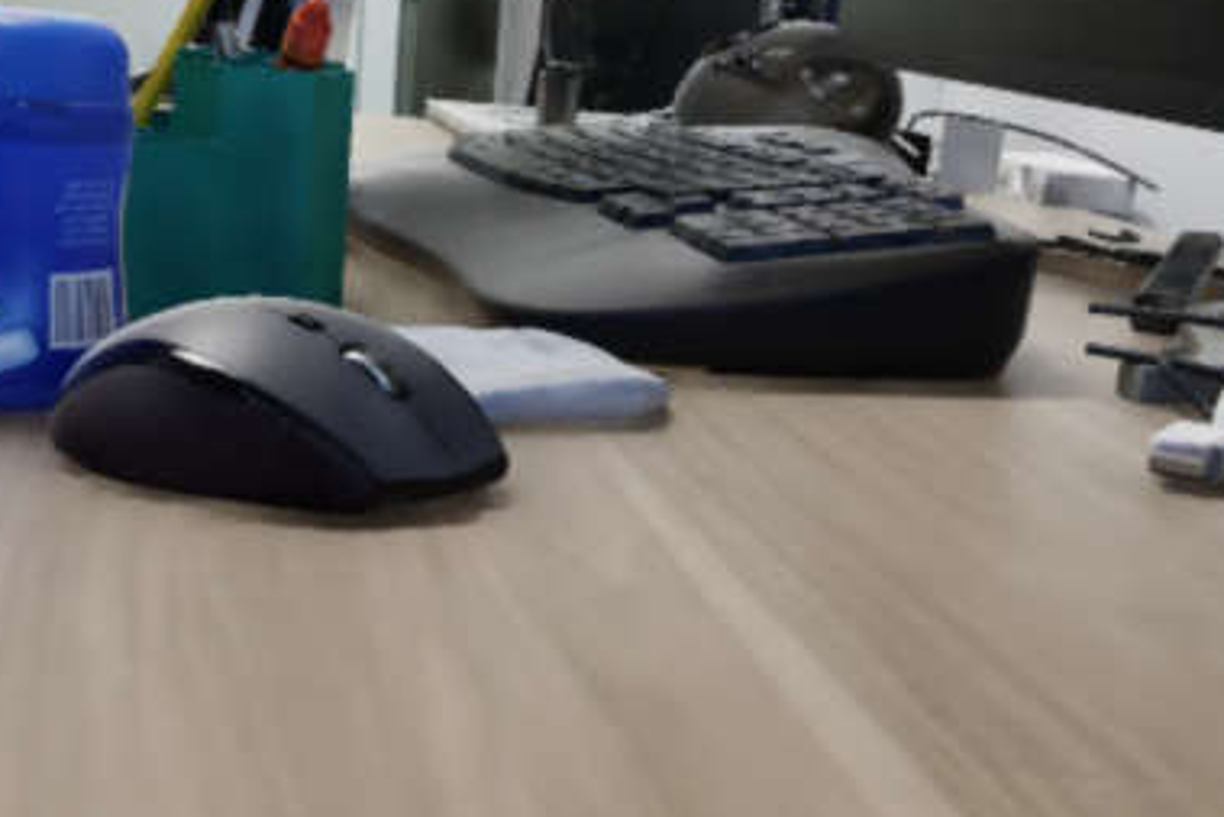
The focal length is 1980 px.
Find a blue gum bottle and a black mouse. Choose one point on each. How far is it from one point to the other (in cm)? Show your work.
Blue gum bottle: pixel (50, 221), depth: about 49.9 cm
Black mouse: pixel (340, 376), depth: about 45.5 cm
Difference in the image plane: about 9.1 cm
Depth difference = 49.9 - 45.5 = 4.4 cm
Distance = sqrt(difference in the image plane^2 + depth difference^2) = sqrt(9.1^2 + 4.4^2) = 10.1 cm
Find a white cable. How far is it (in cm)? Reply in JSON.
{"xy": [1186, 444], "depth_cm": 56.8}
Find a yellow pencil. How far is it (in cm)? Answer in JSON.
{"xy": [195, 20], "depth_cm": 72.2}
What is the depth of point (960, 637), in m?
0.409
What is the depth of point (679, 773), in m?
0.322
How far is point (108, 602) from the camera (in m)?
0.376
